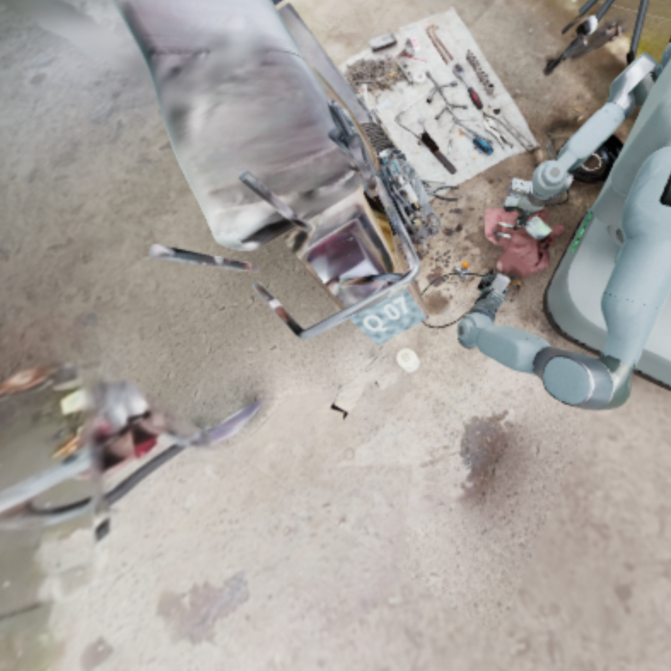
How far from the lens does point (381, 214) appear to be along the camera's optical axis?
78.5 cm

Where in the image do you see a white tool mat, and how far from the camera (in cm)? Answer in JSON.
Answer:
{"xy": [472, 156], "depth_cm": 124.1}

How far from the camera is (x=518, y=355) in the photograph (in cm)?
61.8

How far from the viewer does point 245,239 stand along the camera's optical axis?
0.524 metres

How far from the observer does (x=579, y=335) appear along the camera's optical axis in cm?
86.1

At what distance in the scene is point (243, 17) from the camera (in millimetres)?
558

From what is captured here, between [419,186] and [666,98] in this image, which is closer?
[666,98]

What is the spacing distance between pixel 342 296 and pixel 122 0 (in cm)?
64.3

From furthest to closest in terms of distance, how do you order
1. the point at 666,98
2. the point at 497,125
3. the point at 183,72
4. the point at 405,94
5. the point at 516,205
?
the point at 405,94
the point at 497,125
the point at 516,205
the point at 183,72
the point at 666,98

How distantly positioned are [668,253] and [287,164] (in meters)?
0.574

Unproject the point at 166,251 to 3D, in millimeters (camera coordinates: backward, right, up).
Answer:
(-433, -172, 102)

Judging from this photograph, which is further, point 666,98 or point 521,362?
point 521,362

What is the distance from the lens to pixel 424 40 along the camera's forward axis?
1.439m

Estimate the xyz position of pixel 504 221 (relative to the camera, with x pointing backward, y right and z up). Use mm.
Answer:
(-1132, 697, 463)

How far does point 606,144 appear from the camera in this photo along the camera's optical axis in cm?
103.4

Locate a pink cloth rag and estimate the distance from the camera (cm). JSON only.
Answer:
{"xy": [518, 256], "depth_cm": 107.0}

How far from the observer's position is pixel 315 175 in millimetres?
459

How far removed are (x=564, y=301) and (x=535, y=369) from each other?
1.357 feet

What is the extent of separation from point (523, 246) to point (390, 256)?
0.735m
